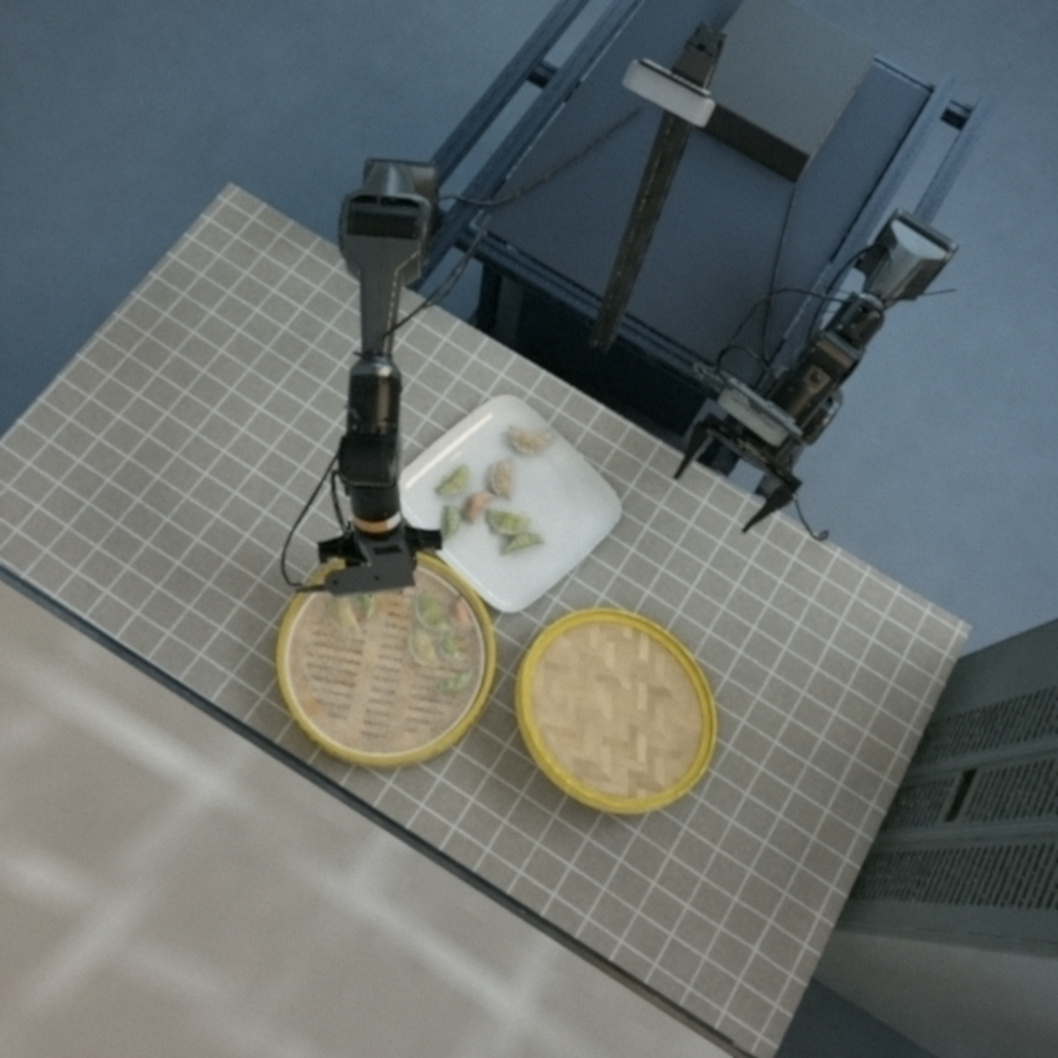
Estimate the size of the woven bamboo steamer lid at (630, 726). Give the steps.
Actual size ~ 26.4 cm
Opposite edges: (539, 635), (691, 787)
Size in the image = sqrt((691 - 539)**2 + (787 - 635)**2) = 215 px
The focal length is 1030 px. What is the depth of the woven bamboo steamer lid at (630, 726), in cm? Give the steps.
Depth = focal length * actual size / size in the image = 1030 * 26.4 / 215 = 126.5 cm
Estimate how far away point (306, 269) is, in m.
1.509
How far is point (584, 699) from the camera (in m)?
1.293
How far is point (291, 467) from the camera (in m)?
1.409
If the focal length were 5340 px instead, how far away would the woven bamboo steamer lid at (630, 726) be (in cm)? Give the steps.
Depth = focal length * actual size / size in the image = 5340 * 26.4 / 215 = 655.7 cm
